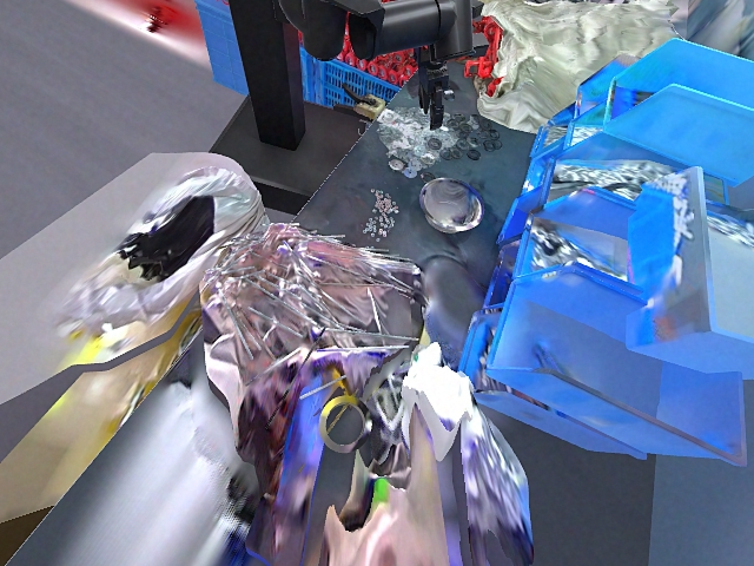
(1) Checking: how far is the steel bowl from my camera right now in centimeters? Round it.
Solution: 97 cm
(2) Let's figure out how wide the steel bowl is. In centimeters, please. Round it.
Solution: 18 cm
